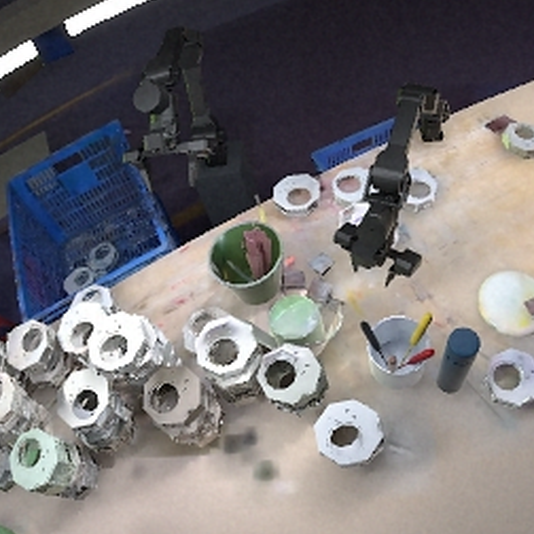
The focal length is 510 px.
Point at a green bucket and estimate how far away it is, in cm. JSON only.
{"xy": [238, 287], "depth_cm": 102.6}
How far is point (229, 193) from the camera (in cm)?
143.7
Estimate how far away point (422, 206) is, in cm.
124.0
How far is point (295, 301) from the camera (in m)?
1.025
